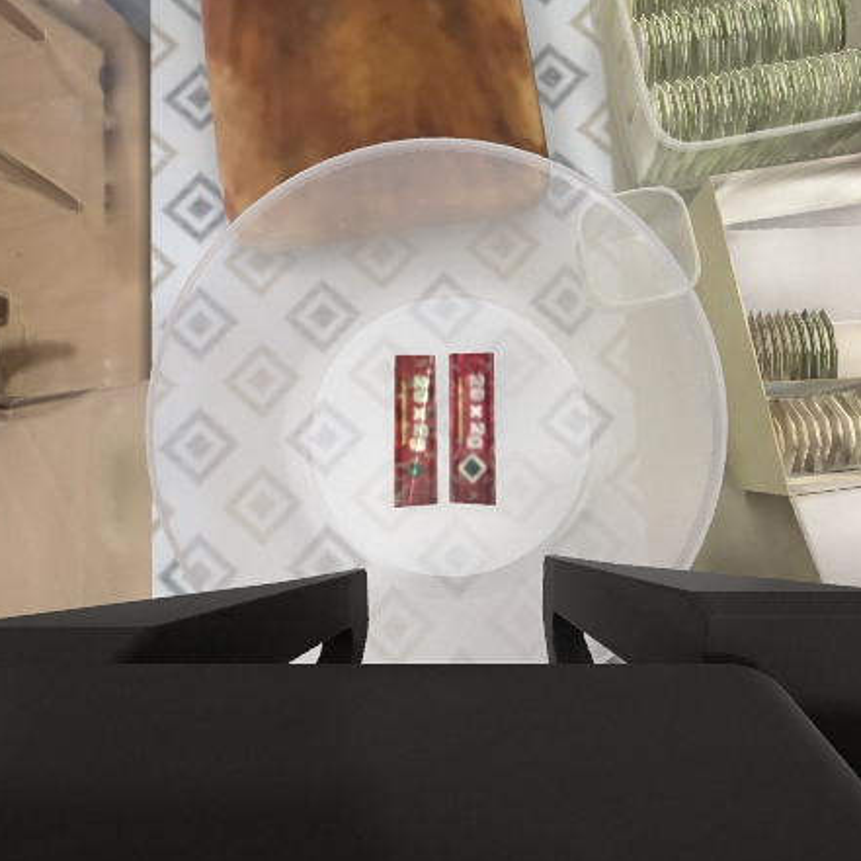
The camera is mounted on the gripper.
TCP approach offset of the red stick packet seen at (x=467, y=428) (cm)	19
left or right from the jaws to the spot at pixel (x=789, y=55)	right
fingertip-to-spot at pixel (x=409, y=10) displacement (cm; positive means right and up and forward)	-4, 24, 25
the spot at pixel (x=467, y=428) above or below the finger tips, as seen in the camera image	above
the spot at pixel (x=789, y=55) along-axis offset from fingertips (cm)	22
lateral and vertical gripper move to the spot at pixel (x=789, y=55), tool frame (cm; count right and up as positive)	18, 21
